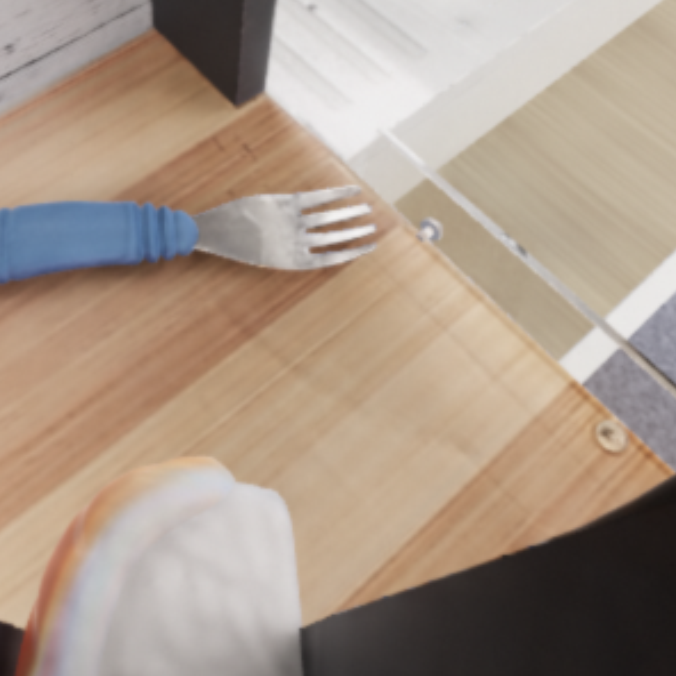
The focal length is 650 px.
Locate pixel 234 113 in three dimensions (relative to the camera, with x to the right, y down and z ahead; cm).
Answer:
(-3.4, -7.4, 20.3)

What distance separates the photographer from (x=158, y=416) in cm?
16.7

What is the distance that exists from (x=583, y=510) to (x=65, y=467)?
0.411 ft

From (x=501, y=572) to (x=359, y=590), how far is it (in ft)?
0.464

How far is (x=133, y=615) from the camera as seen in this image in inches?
2.69

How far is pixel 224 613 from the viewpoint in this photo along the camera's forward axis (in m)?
0.072

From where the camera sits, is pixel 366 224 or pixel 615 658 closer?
pixel 615 658

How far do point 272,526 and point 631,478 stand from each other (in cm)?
13.3

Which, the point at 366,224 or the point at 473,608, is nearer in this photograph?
the point at 473,608

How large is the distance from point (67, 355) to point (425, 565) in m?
0.101

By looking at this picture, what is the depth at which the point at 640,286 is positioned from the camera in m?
0.350

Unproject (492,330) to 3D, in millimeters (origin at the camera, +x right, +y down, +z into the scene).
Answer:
(39, -5, 194)

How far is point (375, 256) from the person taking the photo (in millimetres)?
195

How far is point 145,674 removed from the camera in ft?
0.219

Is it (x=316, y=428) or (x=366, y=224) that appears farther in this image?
(x=366, y=224)

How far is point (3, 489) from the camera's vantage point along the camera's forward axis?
0.153 m

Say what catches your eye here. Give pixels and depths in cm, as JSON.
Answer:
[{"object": "fork", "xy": [122, 240], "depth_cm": 16.4}]

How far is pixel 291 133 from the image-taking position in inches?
8.02
